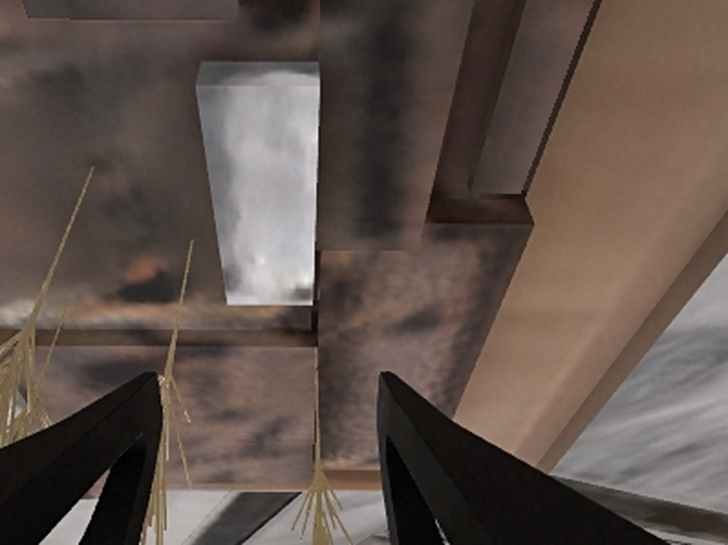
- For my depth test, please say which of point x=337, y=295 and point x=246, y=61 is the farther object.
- point x=337, y=295
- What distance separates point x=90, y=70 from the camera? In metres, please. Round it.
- Somewhere near 0.14 meters.
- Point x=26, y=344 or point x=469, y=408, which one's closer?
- It's point x=26, y=344.
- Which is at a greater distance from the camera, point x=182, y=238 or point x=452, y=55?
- That's point x=182, y=238.
